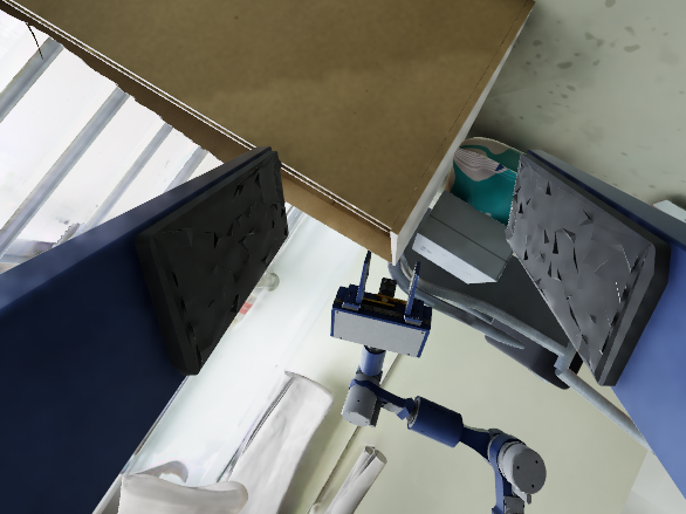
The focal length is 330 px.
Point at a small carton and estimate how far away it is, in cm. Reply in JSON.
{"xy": [468, 249], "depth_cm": 20.7}
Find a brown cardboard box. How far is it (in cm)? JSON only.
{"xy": [265, 19], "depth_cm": 12.7}
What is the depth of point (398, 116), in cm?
12.0
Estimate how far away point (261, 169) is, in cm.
7.6
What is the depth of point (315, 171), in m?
0.12
